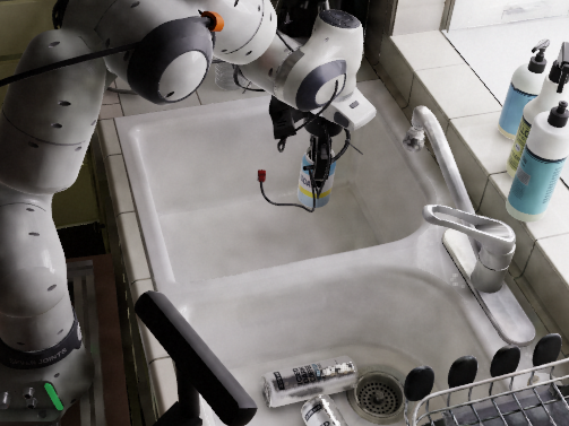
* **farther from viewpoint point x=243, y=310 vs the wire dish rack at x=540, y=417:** Point x=243, y=310.
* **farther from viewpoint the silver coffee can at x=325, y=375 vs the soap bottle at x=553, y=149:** The silver coffee can.
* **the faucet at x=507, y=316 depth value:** 1.21 m.
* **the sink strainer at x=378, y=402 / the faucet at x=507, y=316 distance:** 0.29 m.
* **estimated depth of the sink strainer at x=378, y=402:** 1.36 m.
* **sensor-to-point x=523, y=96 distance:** 1.32 m.
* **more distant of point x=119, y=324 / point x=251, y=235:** Point x=251, y=235.
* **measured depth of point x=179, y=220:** 1.66 m.
